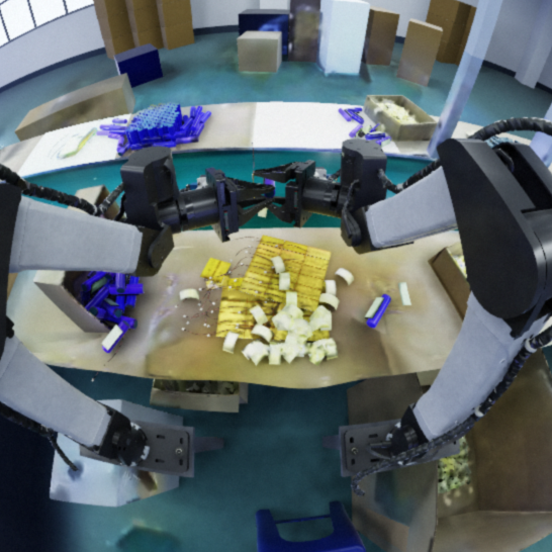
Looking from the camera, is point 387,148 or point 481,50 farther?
point 387,148

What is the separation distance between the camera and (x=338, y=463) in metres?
1.028

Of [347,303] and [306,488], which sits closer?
[347,303]

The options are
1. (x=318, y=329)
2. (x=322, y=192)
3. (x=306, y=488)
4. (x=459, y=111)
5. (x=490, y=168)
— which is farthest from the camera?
(x=306, y=488)

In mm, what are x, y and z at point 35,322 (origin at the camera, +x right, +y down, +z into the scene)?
(-525, 106, 505)

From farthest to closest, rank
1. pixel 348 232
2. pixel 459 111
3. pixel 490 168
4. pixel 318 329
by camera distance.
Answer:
pixel 459 111, pixel 318 329, pixel 348 232, pixel 490 168

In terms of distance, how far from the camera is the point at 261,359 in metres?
0.473

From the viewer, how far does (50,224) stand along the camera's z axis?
18.1 centimetres

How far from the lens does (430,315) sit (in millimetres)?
522

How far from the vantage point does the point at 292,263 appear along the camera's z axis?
577mm

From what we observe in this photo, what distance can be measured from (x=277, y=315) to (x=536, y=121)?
0.454 m

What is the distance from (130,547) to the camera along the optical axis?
792 mm

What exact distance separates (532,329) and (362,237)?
0.246 meters

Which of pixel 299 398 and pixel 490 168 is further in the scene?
pixel 299 398

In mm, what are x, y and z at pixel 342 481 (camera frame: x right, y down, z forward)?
(258, 827, 986)

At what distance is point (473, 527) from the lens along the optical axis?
643 mm

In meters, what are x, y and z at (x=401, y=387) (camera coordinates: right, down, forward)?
(0.341, 0.308, 0.731)

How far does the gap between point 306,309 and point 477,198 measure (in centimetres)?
39.3

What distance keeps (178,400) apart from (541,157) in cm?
115.3

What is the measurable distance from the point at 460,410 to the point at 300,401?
1018mm

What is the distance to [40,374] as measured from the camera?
0.191m

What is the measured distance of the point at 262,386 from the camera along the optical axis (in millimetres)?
1200

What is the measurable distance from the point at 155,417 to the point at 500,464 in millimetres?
1345
